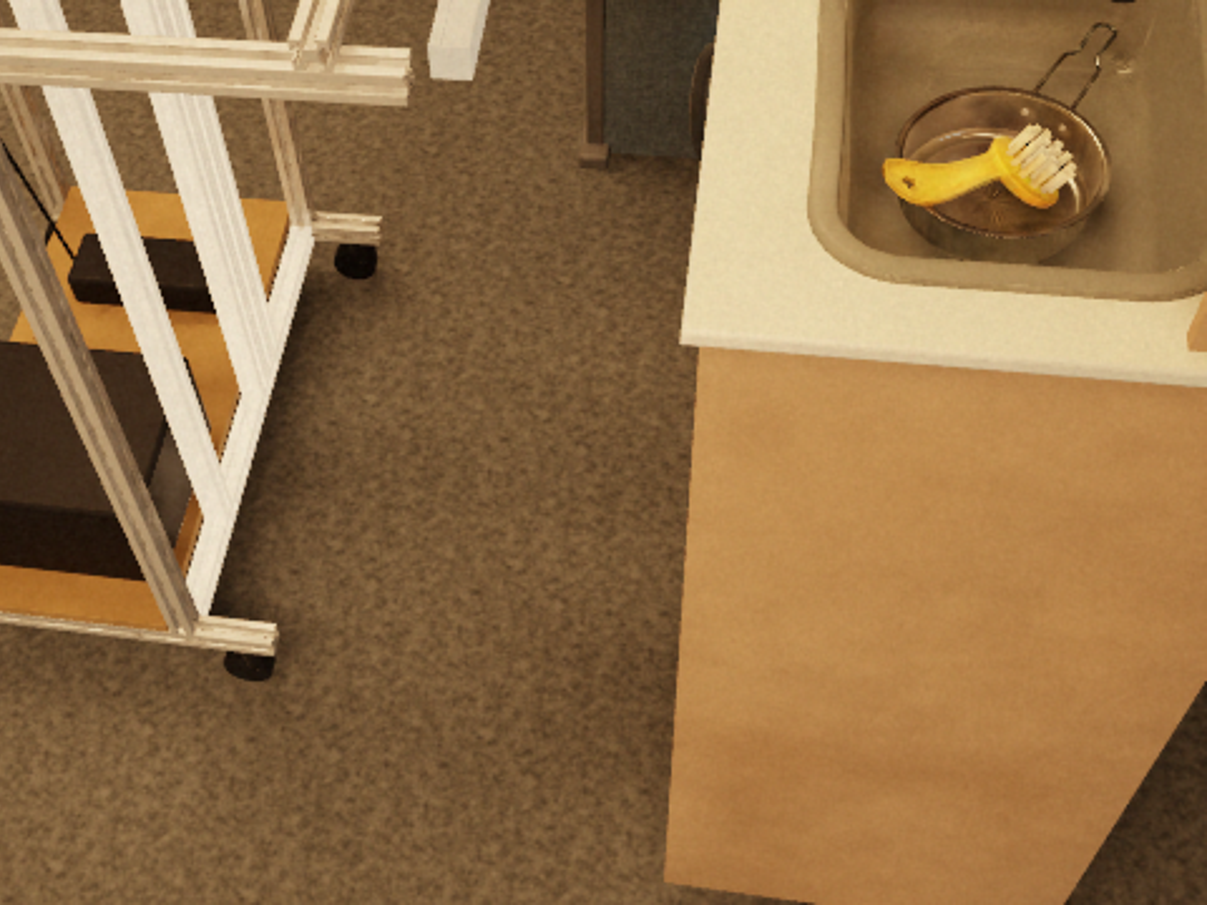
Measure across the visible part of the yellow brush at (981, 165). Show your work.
Physical span ≈ 9.4 cm
Edge pixels: (882, 163), (1076, 167)
Apparent span = √((1076 - 882)² + (167 - 163)²) = 194 px
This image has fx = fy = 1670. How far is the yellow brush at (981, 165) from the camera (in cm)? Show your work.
Distance = focal length × physical span / apparent span = 1670 × 9.4 / 194 = 80.9 cm
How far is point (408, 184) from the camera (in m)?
1.706
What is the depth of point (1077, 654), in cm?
88.3
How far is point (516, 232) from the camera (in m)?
1.654
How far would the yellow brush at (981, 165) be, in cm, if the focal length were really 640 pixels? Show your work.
Distance = focal length × physical span / apparent span = 640 × 9.4 / 194 = 31.0 cm
